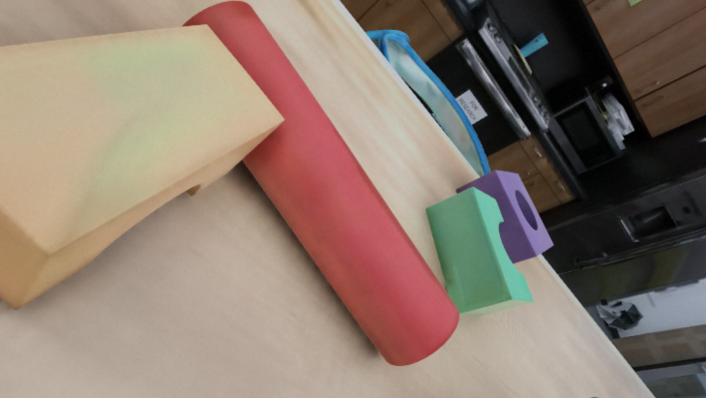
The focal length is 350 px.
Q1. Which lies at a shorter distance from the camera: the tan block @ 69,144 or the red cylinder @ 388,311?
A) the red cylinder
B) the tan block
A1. B

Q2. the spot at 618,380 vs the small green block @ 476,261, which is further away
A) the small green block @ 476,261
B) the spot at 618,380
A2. B

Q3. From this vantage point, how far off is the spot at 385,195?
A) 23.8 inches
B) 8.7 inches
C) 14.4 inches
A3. B

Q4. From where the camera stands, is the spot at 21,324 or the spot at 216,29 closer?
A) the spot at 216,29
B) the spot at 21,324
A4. B

